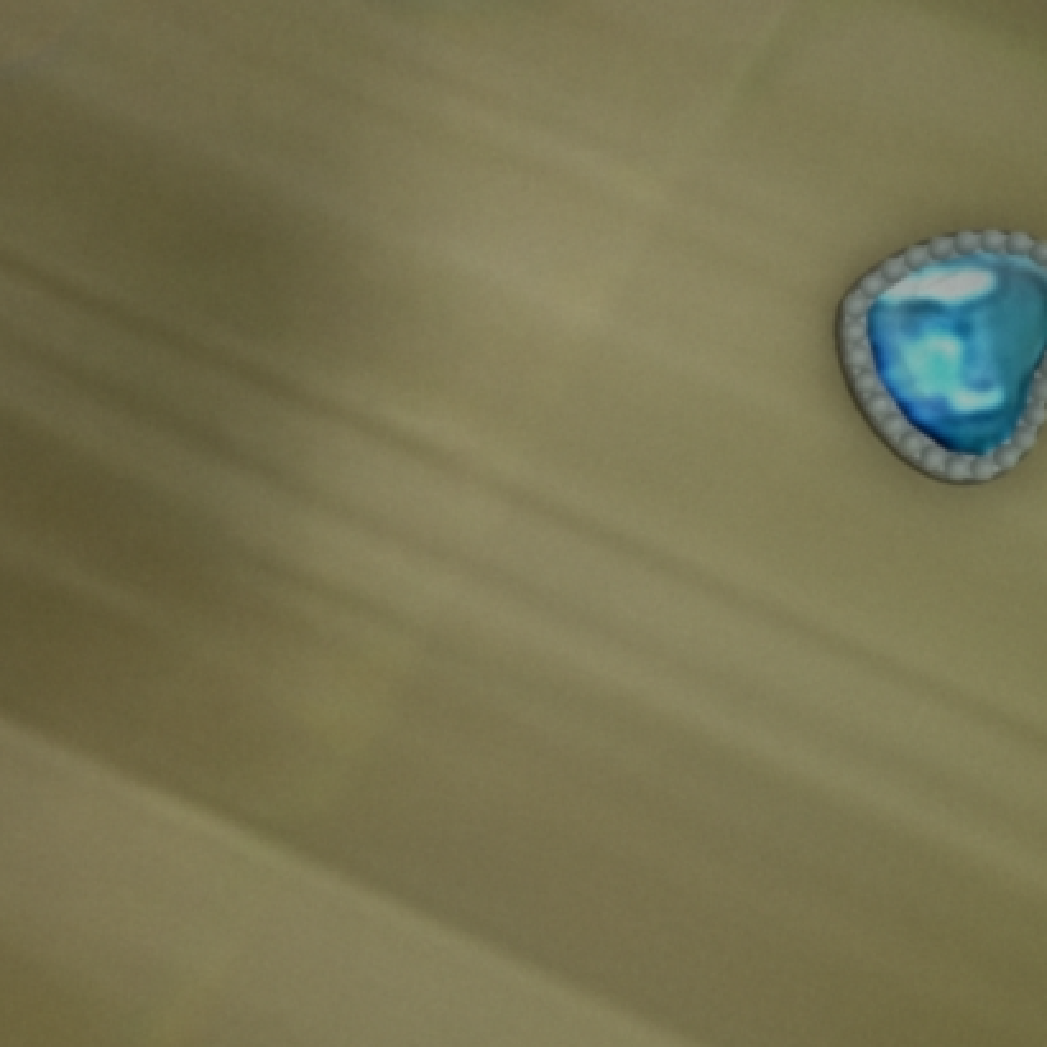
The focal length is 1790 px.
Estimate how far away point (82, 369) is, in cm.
24.4
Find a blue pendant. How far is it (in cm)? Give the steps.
Pixel: (961, 407)
Edges: (960, 232), (960, 485)
Apparent span = 485 - 232 = 253 px
Physical span ≈ 3.3 cm
Distance = focal length × physical span / apparent span = 1790 × 3.3 / 253 = 23.3 cm
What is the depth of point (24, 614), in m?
0.244
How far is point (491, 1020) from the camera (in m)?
0.242
